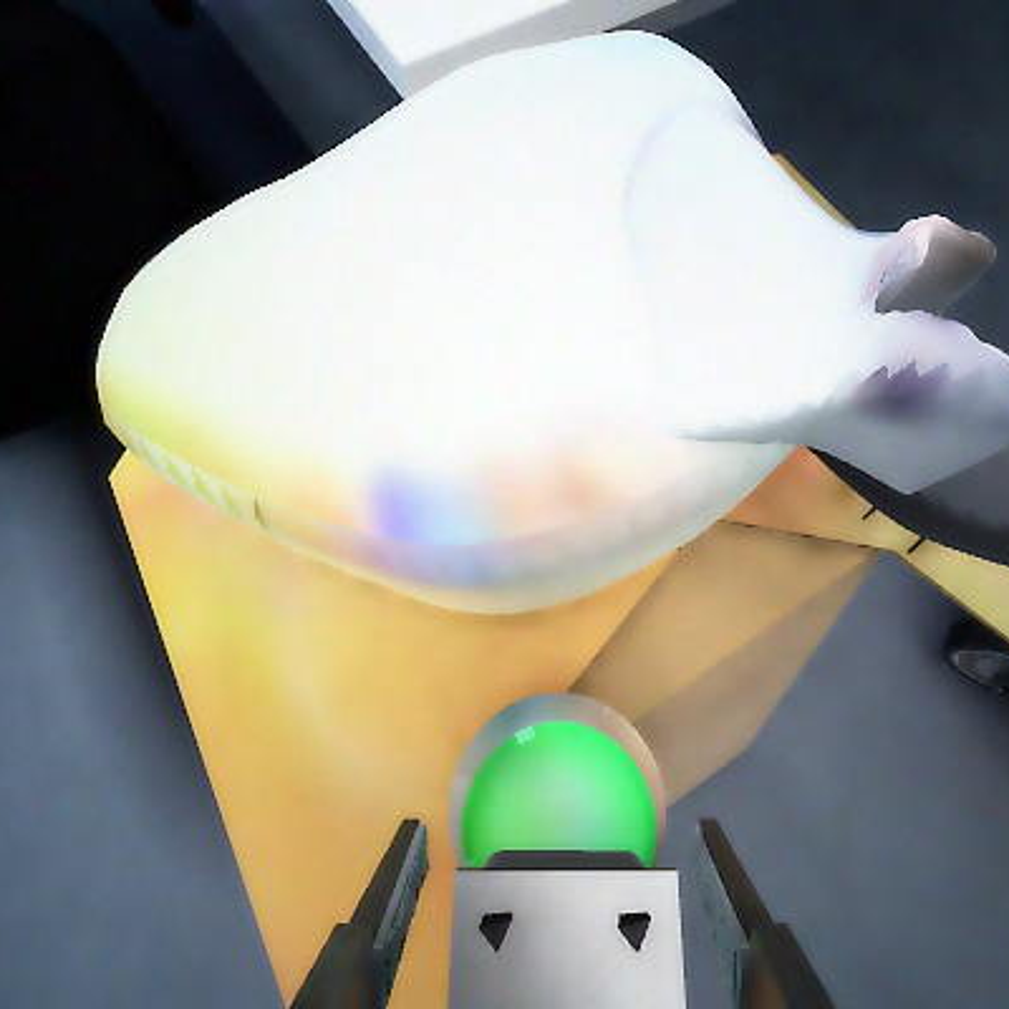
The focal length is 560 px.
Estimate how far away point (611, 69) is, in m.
0.17
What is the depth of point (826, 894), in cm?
73.2
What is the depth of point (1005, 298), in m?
1.06
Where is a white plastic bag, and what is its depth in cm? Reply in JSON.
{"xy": [457, 359], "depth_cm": 15.6}
